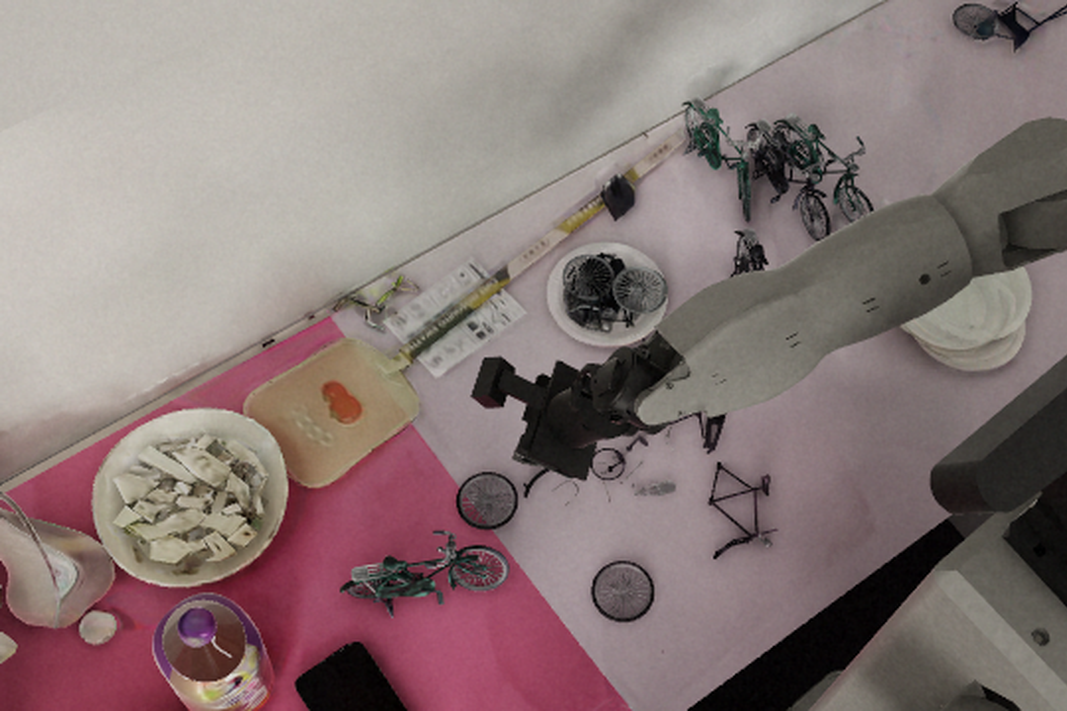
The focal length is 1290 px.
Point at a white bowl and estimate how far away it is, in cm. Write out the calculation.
Position in the image: (151, 433)
Edge pixels: (95, 521), (286, 474)
Size in pixels = √((286 − 95)² + (521 − 474)²) = 197 px
Real size ≈ 20.4 cm
Depth = focal length × real size / size in pixels = 1290 × 20.4 / 197 = 133.6 cm
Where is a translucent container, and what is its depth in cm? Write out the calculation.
Position in the image: (30, 546)
Edge pixels: (16, 617), (61, 527)
Size in pixels = √((61 − 16)² + (617 − 527)²) = 101 px
Real size ≈ 10.1 cm
Depth = focal length × real size / size in pixels = 1290 × 10.1 / 101 = 129.0 cm
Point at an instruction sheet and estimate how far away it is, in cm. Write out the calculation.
Position in the image: (479, 334)
Edge pixels: (428, 369), (514, 300)
Size in pixels = √((514 − 428)² + (369 − 300)²) = 110 px
Real size ≈ 13.7 cm
Depth = focal length × real size / size in pixels = 1290 × 13.7 / 110 = 160.7 cm
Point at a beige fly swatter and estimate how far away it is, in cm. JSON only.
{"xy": [334, 401], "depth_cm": 150.2}
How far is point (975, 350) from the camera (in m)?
1.57
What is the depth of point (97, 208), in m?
1.19
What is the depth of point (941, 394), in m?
1.56
